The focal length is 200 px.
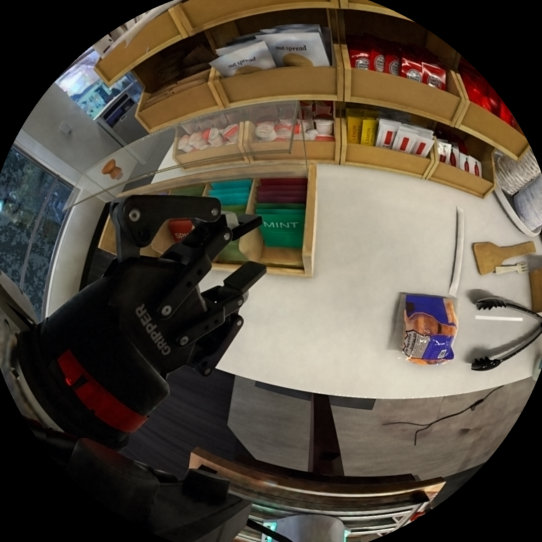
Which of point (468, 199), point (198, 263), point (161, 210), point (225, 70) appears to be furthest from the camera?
point (468, 199)

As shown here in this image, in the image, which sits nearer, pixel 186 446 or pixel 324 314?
pixel 324 314

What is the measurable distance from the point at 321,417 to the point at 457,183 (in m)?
0.807

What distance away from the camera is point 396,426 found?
78.1cm

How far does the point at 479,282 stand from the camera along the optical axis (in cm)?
19.9

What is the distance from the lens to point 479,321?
0.186 meters

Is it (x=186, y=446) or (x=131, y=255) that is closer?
(x=131, y=255)

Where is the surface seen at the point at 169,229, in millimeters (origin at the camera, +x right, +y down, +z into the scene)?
(-152, -62, 266)

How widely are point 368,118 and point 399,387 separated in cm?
39.3

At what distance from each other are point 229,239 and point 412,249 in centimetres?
26.6

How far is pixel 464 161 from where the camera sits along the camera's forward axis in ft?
0.691

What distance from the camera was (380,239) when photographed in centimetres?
25.7

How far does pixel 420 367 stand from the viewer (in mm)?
200

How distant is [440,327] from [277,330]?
0.220m

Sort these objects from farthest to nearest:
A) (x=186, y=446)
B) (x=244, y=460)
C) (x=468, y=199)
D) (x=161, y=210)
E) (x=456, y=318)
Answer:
(x=186, y=446) > (x=244, y=460) > (x=468, y=199) > (x=456, y=318) > (x=161, y=210)

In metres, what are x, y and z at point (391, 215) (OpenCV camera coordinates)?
(0.188, -0.086, 0.261)

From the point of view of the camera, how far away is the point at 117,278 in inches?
2.71

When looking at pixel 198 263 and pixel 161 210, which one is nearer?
pixel 161 210

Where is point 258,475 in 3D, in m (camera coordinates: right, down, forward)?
(-0.026, 0.411, 0.245)

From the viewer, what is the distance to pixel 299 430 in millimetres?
917

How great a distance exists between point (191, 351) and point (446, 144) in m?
0.470

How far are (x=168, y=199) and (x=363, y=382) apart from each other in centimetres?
28.6

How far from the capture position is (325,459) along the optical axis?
1.078 feet
